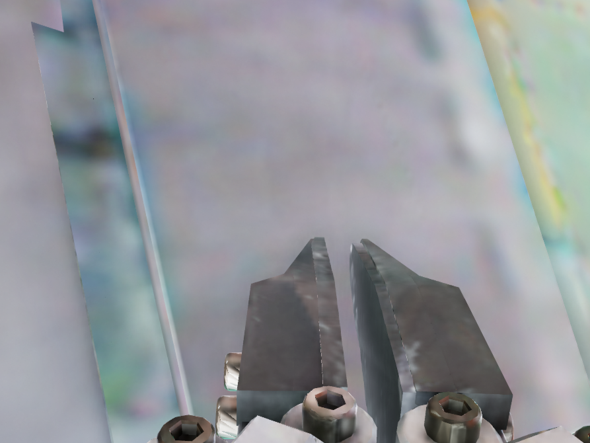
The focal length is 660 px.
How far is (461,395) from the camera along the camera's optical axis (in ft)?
0.21

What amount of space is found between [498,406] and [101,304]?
3.40 inches

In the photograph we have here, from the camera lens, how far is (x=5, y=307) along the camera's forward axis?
12.8 centimetres

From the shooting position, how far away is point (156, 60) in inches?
5.76

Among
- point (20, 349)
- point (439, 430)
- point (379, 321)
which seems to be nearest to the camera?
point (439, 430)

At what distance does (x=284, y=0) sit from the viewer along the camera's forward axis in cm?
16.5

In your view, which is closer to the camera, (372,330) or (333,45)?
(372,330)

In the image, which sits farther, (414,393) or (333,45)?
(333,45)

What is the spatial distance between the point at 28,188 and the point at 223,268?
0.142 ft

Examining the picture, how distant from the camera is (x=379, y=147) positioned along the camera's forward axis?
6.54 inches

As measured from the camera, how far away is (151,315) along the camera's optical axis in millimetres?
137

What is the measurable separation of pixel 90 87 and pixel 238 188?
0.129ft

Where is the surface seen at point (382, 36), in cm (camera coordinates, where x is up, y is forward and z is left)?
(5.0, 17.6, -2.4)

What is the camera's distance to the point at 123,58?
0.469 ft

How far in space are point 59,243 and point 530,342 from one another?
0.12m

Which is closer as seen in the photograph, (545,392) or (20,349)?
(20,349)

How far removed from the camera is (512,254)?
0.18m

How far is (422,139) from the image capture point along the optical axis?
6.80 inches

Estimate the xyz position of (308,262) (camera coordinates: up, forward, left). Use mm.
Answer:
(-7, 110, -2)

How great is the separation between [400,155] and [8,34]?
0.10 metres

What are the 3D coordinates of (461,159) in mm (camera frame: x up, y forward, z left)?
(17, 177, -45)

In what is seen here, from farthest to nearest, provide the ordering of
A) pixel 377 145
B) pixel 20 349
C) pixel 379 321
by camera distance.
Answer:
pixel 377 145
pixel 20 349
pixel 379 321
